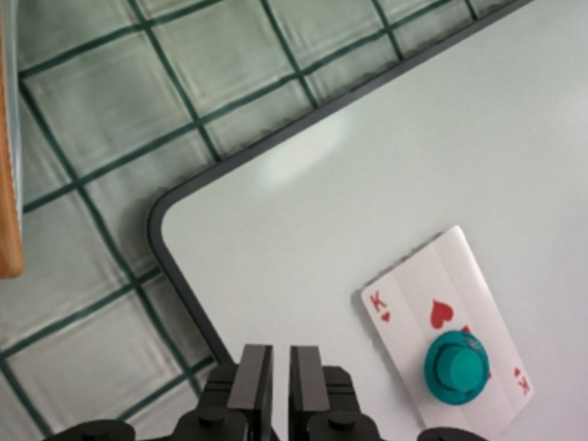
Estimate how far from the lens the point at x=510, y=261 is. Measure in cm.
approx. 27.8cm
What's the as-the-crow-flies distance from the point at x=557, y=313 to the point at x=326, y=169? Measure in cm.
approx. 13.3cm
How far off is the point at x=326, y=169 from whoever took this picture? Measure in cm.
approx. 24.3cm
